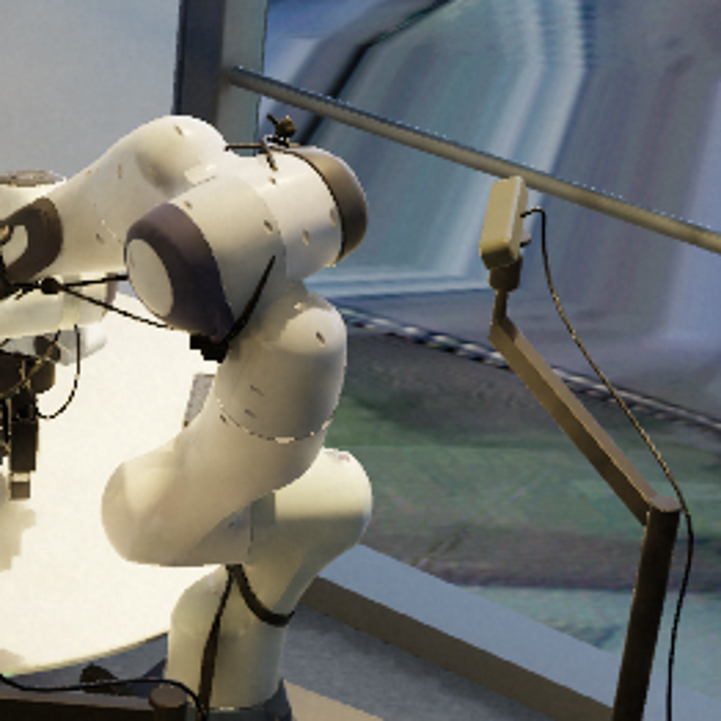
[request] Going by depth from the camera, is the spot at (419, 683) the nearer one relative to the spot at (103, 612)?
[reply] No
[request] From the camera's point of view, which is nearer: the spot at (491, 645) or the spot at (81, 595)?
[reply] spot at (81, 595)
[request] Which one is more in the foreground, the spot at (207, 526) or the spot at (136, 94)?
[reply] spot at (207, 526)
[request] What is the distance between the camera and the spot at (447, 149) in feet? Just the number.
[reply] 13.3
